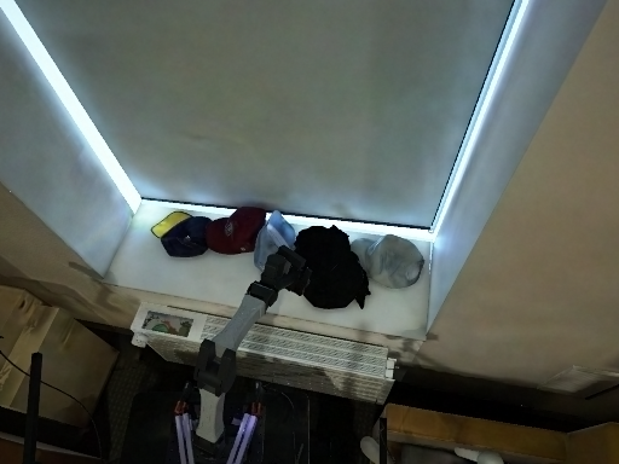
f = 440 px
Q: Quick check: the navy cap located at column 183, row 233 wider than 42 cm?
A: no
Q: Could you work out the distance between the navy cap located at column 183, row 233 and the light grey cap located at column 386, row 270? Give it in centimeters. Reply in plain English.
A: The navy cap located at column 183, row 233 and the light grey cap located at column 386, row 270 sit about 82 cm from each other.
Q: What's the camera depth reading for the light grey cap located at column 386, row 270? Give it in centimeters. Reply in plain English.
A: In camera coordinates, the light grey cap located at column 386, row 270 has a depth of 158 cm.
